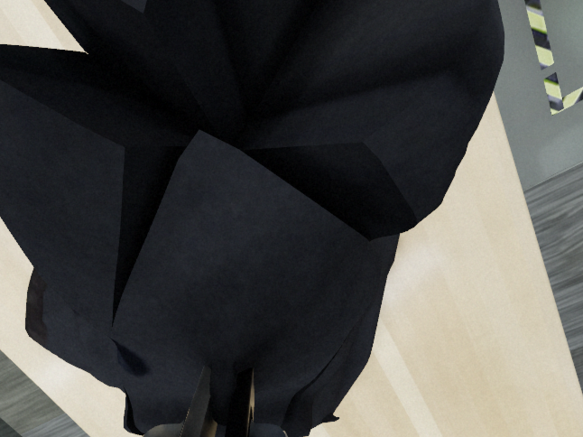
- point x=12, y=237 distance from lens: 27.3 cm
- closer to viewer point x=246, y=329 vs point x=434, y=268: point x=246, y=329
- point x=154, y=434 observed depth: 7.2 cm
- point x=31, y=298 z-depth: 24.8 cm
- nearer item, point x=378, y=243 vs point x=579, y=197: point x=378, y=243
